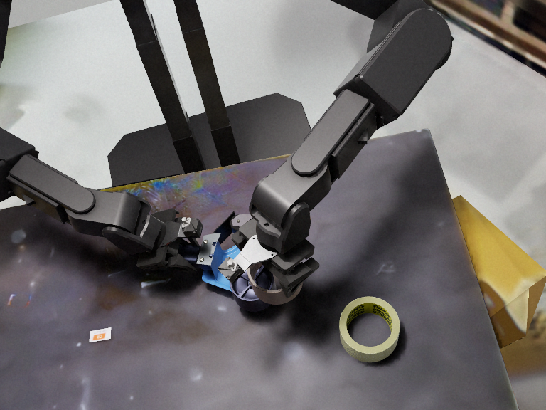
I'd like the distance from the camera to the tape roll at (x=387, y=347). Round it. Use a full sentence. The distance from the camera to the tape roll at (x=387, y=347) is 1.1 m.
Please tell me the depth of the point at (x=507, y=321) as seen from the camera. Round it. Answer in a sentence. The camera's distance to the point at (x=507, y=321) comes out to 1.2 m.
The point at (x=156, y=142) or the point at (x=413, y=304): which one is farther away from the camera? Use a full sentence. Of the point at (x=156, y=142) and the point at (x=413, y=304), the one farther from the camera is the point at (x=156, y=142).
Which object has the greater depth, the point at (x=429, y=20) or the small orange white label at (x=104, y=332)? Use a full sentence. Of the point at (x=429, y=20) and the small orange white label at (x=104, y=332), the more remote from the camera is the small orange white label at (x=104, y=332).
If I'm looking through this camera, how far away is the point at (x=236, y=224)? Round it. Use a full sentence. In camera coordinates, the point at (x=236, y=224) has a depth of 1.2 m.
